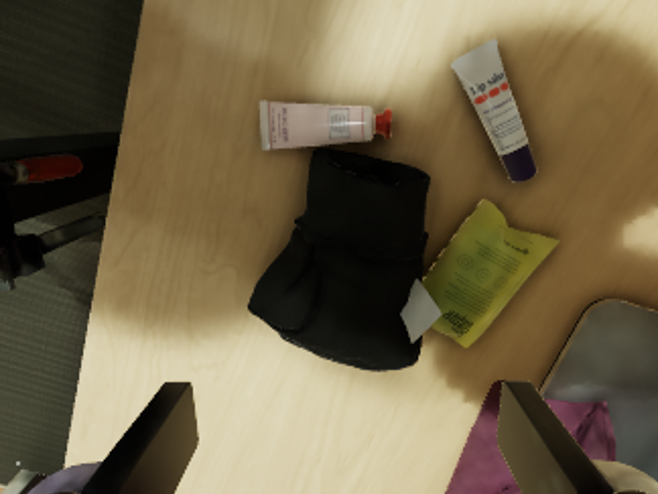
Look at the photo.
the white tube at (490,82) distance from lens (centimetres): 22
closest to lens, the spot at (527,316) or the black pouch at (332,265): black pouch at (332,265)
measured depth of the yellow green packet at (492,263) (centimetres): 25
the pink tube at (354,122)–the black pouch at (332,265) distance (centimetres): 9
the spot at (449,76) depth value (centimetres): 23
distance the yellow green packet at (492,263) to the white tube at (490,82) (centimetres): 11
